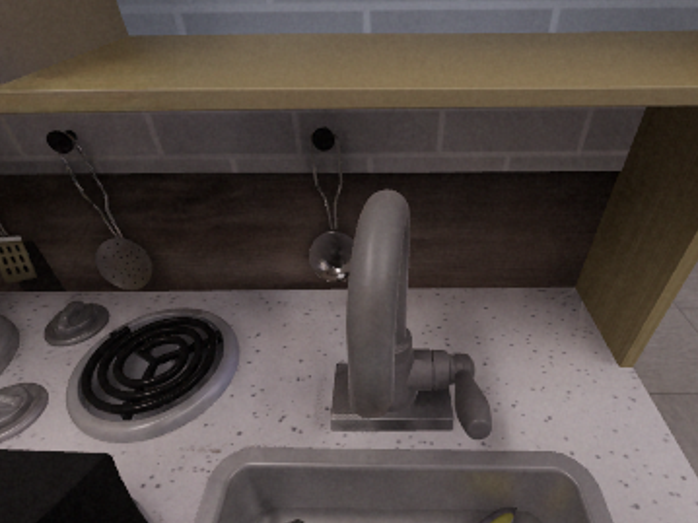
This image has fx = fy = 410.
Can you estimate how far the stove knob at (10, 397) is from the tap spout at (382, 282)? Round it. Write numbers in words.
thirty-three centimetres
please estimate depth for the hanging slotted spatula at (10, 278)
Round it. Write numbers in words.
forty-two centimetres
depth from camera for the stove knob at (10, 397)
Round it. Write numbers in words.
thirty-three centimetres
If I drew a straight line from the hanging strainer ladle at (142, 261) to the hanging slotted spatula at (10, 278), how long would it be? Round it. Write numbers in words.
thirteen centimetres
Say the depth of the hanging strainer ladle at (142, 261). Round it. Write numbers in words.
forty-one centimetres
